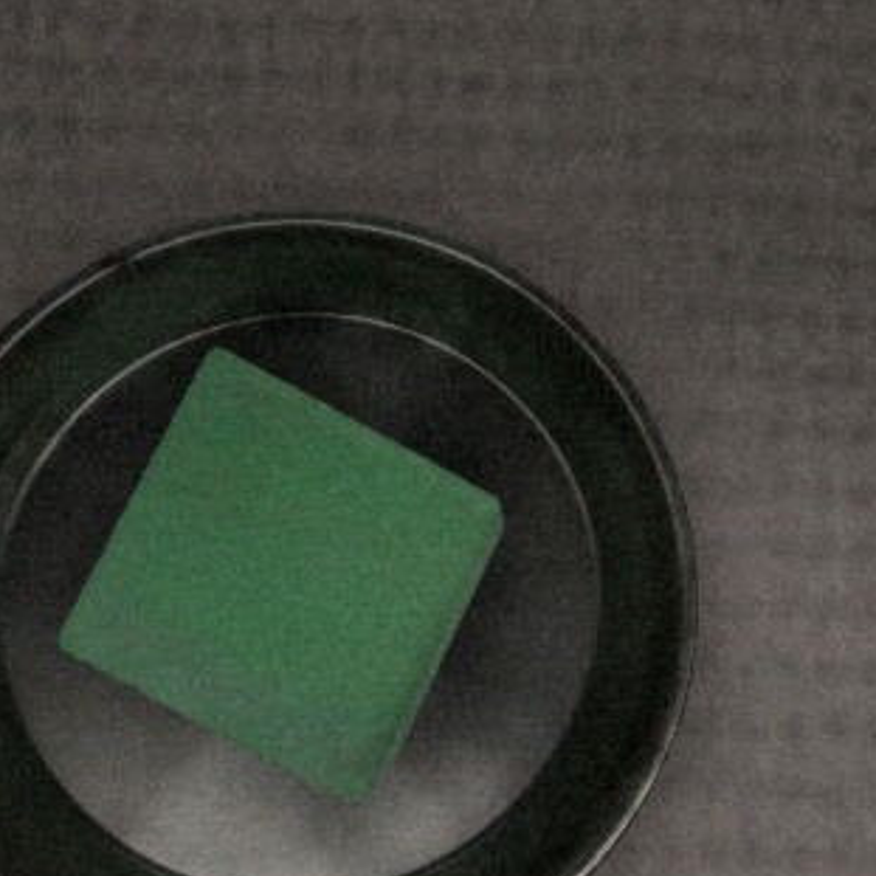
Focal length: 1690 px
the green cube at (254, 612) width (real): 5.5 centimetres
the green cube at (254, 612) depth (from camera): 26.1 centimetres
